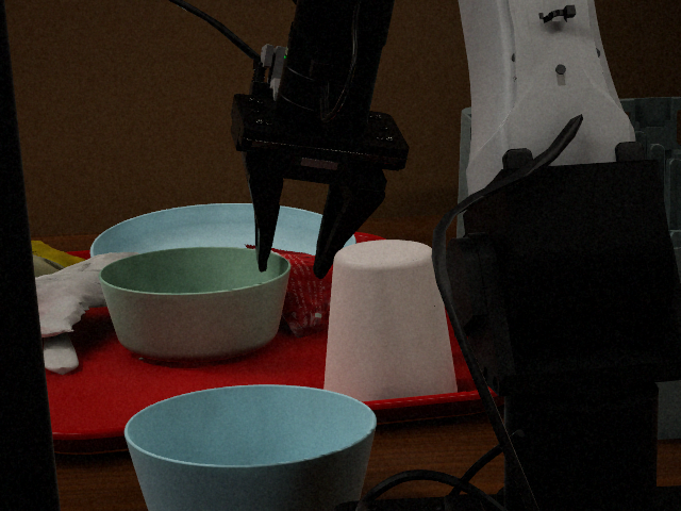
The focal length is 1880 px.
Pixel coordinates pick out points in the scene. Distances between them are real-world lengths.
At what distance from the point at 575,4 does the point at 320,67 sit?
340mm

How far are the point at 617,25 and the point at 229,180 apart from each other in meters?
0.337

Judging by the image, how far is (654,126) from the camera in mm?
1460

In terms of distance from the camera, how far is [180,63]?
1495 millimetres

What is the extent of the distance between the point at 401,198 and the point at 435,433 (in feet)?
1.771

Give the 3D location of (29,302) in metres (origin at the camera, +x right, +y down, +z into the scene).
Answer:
(-0.115, 0.017, 0.695)

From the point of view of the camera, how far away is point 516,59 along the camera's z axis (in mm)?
767

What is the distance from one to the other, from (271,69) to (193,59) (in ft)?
0.929

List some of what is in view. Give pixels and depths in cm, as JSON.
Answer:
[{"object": "light green bowl", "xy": [183, 294], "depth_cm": 111.0}]

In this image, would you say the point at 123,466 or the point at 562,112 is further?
the point at 123,466

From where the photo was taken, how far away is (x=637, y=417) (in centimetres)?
74.5

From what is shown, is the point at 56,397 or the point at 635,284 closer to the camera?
the point at 635,284

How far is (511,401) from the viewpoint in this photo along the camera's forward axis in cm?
75.8

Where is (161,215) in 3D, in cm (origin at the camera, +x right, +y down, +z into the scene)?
(-13.2, -2.9, 138.3)

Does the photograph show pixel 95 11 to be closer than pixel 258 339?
No

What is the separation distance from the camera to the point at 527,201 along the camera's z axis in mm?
747

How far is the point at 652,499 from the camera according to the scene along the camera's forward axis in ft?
2.506

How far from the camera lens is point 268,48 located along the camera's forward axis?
1.210 metres
